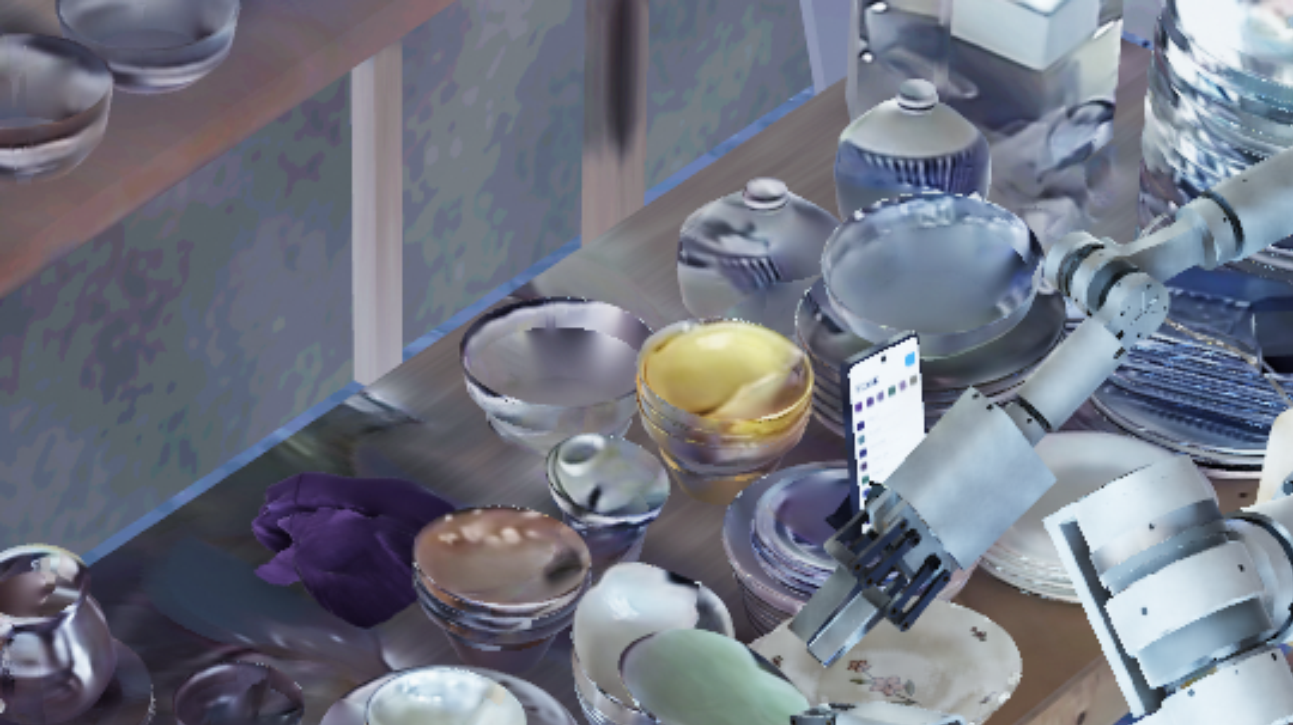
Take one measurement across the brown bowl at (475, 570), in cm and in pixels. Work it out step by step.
Actual span ≈ 13.1 cm
Edges: (414, 561), (591, 561)
Apparent span = 591 - 414 = 177 px
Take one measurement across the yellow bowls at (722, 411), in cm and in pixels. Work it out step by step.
Actual span ≈ 13.3 cm
Edges: (639, 411), (811, 411)
Apparent span = 811 - 639 = 172 px
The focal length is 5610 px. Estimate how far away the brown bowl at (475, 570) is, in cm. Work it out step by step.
Depth = focal length * actual span / apparent span = 5610 * 13.1 / 177 = 415.2 cm
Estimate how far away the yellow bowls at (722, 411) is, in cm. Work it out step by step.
Depth = focal length * actual span / apparent span = 5610 * 13.3 / 172 = 433.8 cm
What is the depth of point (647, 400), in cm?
433.5
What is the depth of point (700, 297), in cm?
453.0
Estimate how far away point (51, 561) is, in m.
3.984
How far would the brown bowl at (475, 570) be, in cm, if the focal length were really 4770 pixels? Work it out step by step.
Depth = focal length * actual span / apparent span = 4770 * 13.1 / 177 = 353.0 cm
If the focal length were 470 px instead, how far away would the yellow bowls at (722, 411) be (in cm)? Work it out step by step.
Depth = focal length * actual span / apparent span = 470 * 13.3 / 172 = 36.3 cm
